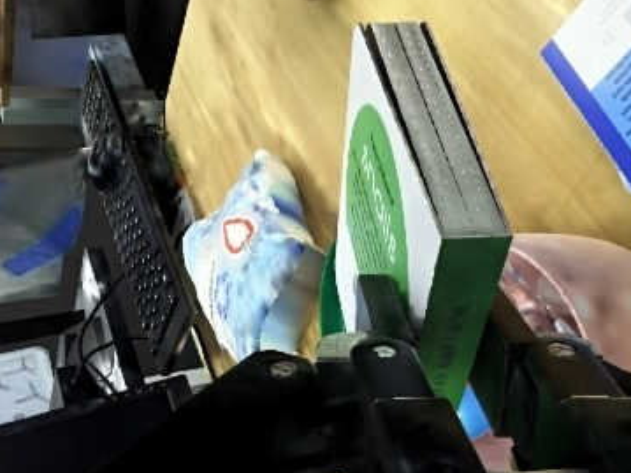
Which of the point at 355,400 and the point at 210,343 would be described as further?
the point at 210,343

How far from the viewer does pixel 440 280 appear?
13.7cm

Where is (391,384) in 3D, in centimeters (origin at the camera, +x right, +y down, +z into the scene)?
(1.2, 2.4, 11.6)

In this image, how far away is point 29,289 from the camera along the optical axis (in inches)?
44.40

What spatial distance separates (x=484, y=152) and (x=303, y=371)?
359 millimetres

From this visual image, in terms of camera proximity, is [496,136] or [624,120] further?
[496,136]

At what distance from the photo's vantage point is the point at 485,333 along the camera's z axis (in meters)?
0.150

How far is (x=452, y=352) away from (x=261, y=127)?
583 millimetres

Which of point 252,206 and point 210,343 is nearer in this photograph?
point 252,206

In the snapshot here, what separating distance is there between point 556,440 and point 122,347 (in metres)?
0.941

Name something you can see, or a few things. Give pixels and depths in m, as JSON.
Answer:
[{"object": "keyboard", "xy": [145, 271], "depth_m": 0.857}]

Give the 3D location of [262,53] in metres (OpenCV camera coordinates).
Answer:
(-0.052, -0.178, 0.699)

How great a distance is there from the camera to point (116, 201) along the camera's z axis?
931mm

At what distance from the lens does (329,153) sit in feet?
1.995

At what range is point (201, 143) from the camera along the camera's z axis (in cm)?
85.1

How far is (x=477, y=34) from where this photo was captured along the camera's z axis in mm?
452

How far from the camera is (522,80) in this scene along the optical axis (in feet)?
1.389

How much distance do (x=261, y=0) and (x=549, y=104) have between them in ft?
1.223
